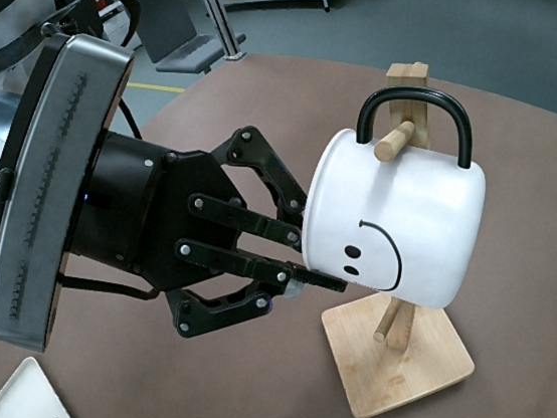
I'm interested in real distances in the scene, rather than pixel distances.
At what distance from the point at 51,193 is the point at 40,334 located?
2.01 inches

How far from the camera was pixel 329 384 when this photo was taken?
1.368 feet

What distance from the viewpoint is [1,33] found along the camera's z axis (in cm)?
14.1

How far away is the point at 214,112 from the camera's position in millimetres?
934

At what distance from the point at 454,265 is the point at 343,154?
0.08 metres

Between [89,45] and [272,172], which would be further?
[272,172]

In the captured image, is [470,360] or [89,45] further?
[470,360]

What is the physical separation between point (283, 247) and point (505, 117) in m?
0.57

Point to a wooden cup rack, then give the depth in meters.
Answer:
(423, 349), 0.386 meters

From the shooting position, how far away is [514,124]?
639 mm

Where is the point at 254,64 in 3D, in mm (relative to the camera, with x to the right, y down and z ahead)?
(-70, -464, 1076)

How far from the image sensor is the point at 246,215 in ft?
0.62

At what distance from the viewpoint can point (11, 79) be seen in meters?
0.17

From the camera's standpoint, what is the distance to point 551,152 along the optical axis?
0.57m

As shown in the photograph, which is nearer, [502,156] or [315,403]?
[315,403]

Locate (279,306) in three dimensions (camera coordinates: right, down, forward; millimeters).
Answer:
(2, 145, 511)

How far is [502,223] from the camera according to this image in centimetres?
50.2

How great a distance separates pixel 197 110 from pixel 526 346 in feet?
3.09

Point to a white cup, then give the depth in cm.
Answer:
[437, 197], 16.0 cm
